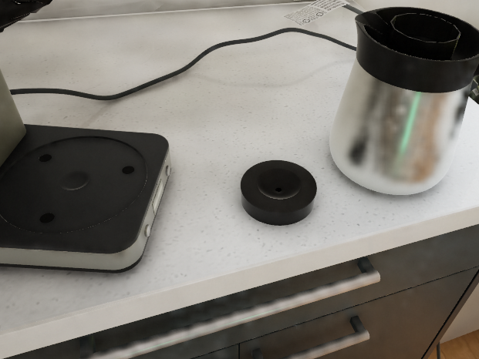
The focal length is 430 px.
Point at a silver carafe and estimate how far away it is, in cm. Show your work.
Location: (380, 102)
Edge pixels: (405, 194), (445, 13)
Size in the image = √((445 - 405)² + (194 - 13)²) = 185 px
Actual size ≈ 20.3 cm
Depth = focal length × actual size / size in the image = 430 × 20.3 / 185 = 47.2 cm
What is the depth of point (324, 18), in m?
0.893
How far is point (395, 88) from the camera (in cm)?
43.5
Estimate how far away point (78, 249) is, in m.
0.383
